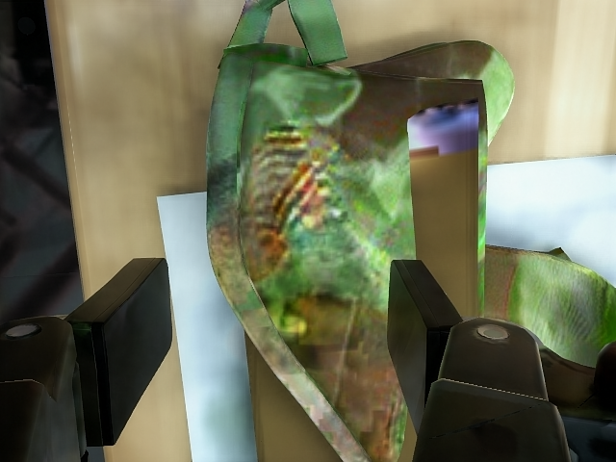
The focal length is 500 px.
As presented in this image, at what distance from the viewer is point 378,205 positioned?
0.139 m

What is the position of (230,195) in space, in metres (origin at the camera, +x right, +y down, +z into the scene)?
(-0.020, -0.009, 0.128)

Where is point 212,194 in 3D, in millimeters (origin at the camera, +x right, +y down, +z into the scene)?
(-24, -9, 127)

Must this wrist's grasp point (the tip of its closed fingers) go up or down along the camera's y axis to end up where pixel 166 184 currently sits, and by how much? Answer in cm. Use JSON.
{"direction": "up", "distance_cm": 3.2}

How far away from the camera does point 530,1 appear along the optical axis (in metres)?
0.184

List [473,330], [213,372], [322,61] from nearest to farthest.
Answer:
[473,330] → [322,61] → [213,372]

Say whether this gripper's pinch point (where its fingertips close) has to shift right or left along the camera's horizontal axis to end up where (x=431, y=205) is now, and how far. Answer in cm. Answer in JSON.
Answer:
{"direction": "right", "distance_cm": 4.2}

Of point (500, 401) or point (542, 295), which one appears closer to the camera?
point (500, 401)

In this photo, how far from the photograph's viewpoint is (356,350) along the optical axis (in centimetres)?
14.7

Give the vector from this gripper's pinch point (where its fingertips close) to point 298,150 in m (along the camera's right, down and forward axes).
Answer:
(0.005, -0.036, 0.011)

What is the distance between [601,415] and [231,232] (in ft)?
0.292

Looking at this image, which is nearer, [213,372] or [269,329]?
[269,329]

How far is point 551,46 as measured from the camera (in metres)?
0.189

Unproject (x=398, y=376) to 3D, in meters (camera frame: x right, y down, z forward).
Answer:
(0.018, 0.030, 0.102)

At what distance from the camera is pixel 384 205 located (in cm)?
14.0

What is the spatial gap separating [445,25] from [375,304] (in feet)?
0.350

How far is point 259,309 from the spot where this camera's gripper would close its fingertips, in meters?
0.018

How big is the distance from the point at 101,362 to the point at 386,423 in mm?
106

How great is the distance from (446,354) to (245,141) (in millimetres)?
83

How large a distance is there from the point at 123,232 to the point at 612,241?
0.645 feet

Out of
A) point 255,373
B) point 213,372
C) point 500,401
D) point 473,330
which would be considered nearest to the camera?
point 500,401

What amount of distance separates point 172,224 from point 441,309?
0.120 metres

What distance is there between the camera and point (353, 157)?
0.135 meters

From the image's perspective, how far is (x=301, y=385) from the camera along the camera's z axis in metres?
0.145

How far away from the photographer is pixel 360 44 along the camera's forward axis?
179 millimetres

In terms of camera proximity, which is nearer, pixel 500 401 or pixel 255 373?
pixel 500 401

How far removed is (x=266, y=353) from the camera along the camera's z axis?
0.458ft
